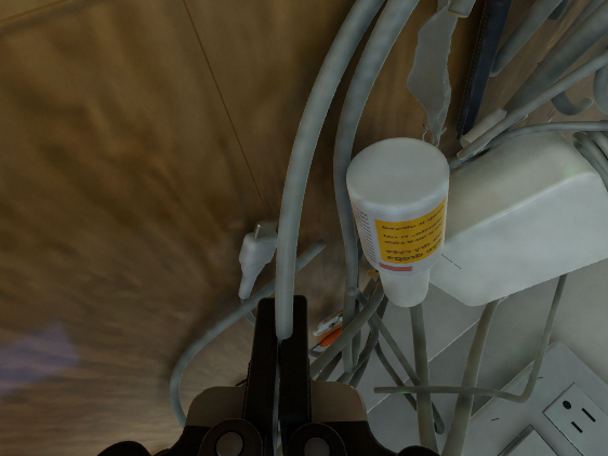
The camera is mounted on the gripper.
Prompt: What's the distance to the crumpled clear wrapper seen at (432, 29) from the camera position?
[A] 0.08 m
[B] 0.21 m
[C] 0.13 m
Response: A

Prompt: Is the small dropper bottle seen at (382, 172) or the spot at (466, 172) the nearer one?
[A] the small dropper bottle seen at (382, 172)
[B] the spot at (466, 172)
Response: A

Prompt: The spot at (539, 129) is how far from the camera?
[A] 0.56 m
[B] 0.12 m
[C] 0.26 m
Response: B

